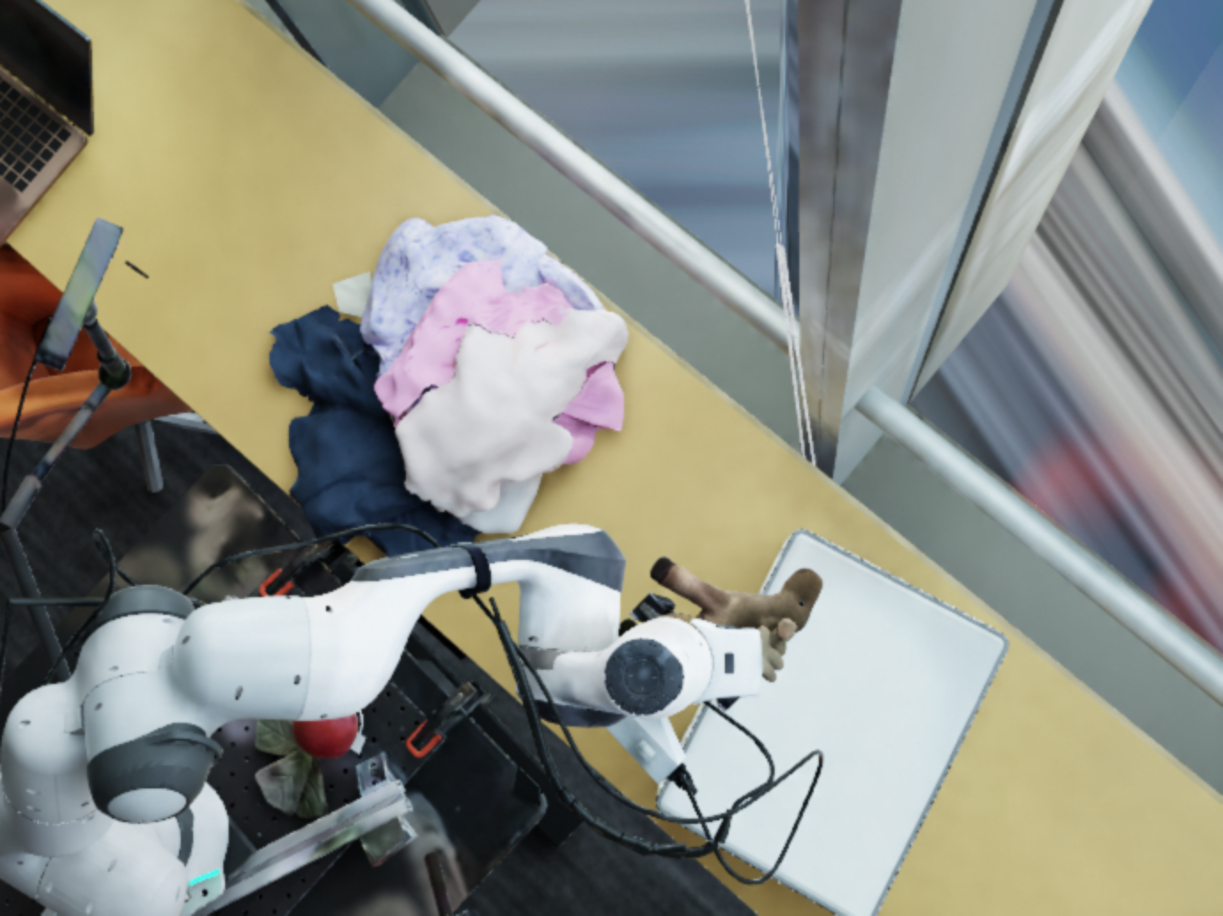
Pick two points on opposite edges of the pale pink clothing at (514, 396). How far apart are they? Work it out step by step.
Actual size ≈ 29.9 cm
Edge pixels: (435, 506), (577, 310)
Size in the image = √((577 - 435)² + (506 - 310)²) = 242 px
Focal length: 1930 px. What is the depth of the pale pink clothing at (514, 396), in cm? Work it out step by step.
Depth = focal length · actual size / size in the image = 1930 · 29.9 / 242 = 238.5 cm
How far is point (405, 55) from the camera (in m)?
3.283
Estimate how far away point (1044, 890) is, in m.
2.247
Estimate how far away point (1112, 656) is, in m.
2.980
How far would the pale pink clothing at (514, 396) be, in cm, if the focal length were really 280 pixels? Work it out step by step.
Depth = focal length · actual size / size in the image = 280 · 29.9 / 242 = 34.6 cm
